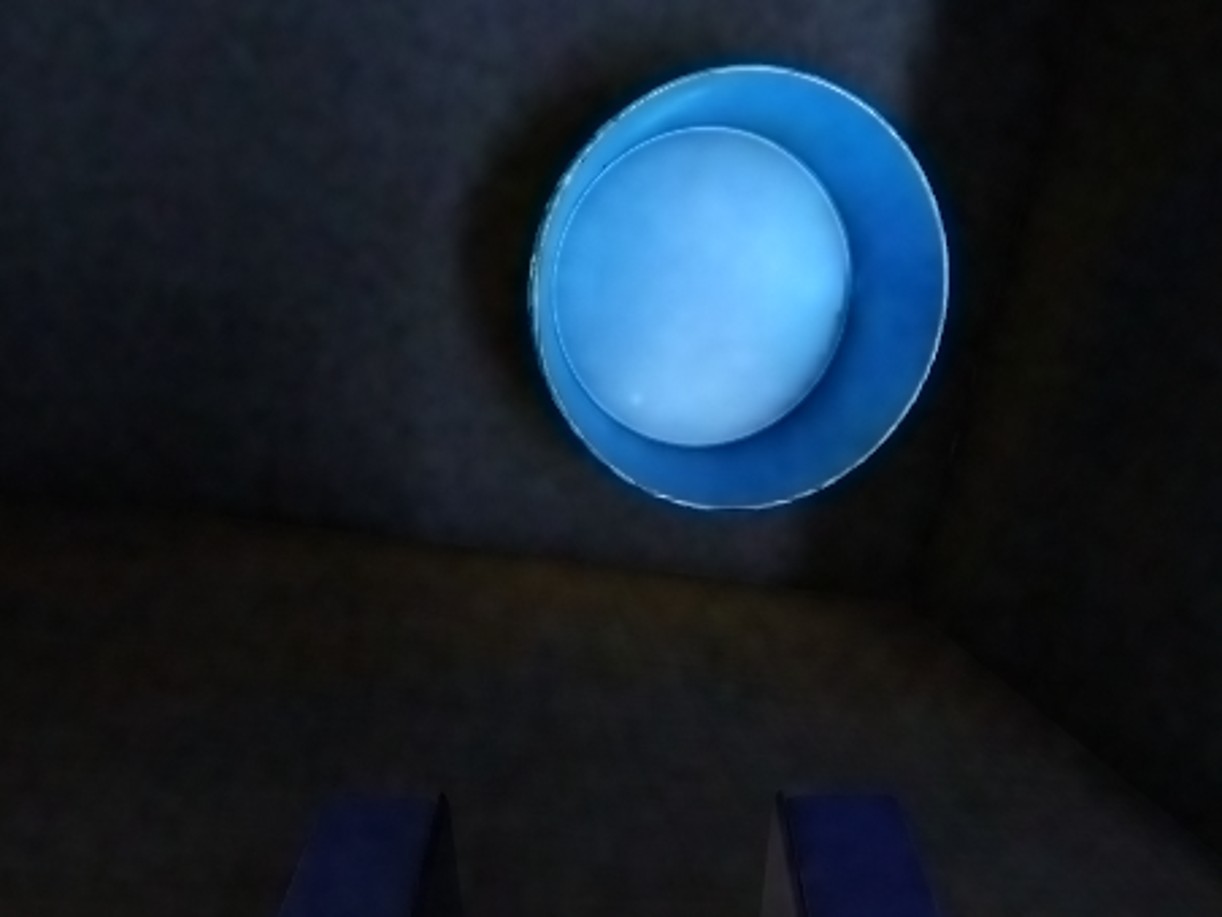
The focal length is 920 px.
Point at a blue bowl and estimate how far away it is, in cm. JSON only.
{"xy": [761, 198], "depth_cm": 28.2}
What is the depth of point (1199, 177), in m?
0.24
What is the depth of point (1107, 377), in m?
0.26
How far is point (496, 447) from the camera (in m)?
0.30
